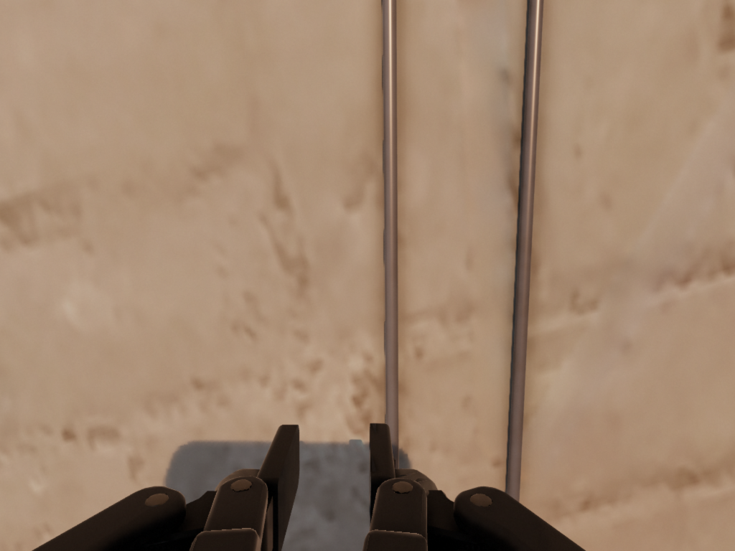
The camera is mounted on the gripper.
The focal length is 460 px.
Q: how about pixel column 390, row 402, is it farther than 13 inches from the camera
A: No.
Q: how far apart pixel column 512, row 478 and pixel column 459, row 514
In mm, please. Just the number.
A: 146
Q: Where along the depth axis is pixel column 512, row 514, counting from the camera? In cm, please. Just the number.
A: 10.2
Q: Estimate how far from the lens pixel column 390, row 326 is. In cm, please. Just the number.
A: 22.3
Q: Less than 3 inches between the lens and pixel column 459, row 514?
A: No.
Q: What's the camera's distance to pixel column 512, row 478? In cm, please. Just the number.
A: 23.2
